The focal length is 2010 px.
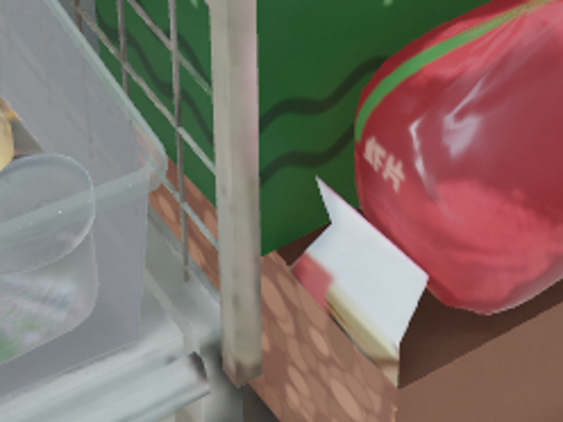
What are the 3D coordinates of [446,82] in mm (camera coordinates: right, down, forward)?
(75, -59, 917)

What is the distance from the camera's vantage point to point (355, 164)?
3.123 ft

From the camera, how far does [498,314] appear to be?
3.165ft

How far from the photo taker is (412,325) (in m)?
0.960

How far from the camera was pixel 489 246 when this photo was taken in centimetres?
91.1

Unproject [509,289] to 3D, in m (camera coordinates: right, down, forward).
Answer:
(0.105, 0.036, 0.923)

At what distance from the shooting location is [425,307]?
96.8cm

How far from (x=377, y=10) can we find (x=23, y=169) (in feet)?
0.583

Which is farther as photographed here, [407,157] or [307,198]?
[307,198]

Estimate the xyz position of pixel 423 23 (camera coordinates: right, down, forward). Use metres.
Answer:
(0.067, -0.089, 0.951)

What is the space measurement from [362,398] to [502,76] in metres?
0.173

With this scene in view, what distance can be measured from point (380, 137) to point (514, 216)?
0.071 m

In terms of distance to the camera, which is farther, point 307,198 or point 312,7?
point 307,198

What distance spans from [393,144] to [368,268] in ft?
0.218

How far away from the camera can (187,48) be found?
3.140 ft

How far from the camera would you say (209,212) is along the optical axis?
3.441ft

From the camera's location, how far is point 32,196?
0.899 m

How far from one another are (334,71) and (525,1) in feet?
0.324

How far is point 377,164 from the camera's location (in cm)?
92.3

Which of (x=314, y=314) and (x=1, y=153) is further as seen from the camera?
(x=314, y=314)
